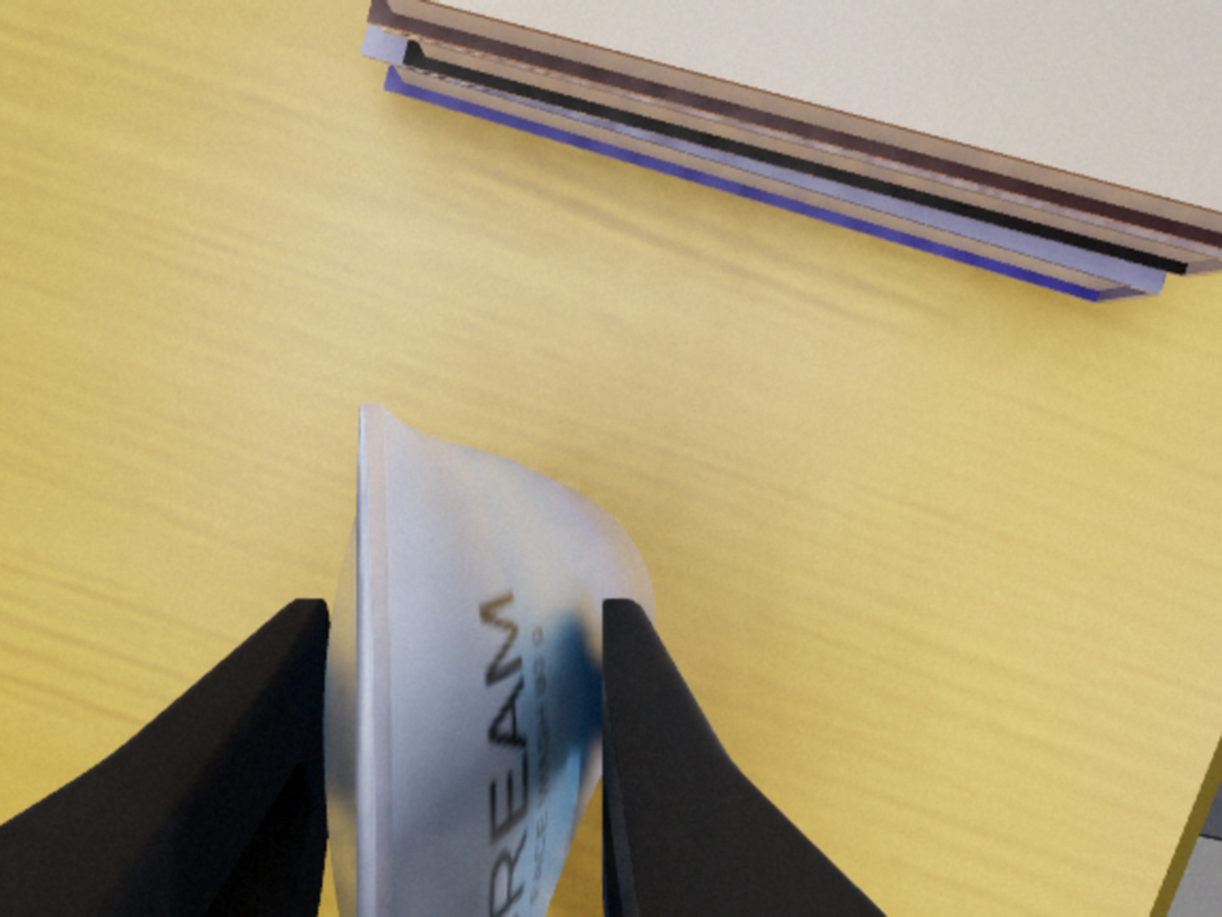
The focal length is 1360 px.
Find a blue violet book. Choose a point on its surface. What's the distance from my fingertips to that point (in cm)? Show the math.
Where the fingertips would meet: pixel (469, 651), depth ≈ 12.5 cm
Blue violet book: pixel (1068, 272), depth ≈ 29.1 cm
Forward = object depth - fingertip depth = 29.1 - 12.5 = 16.6 cm
Right of the fingertips ≈ 11.2 cm
Down from the fingertips ≈ -5.7 cm
Straight-line distance = √(forward² + right² + down²) = √(16.6² + 11.2² + (-5.7)²) = 20.8 cm
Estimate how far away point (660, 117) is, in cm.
26.1
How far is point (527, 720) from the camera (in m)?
0.10
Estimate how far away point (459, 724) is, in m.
0.09
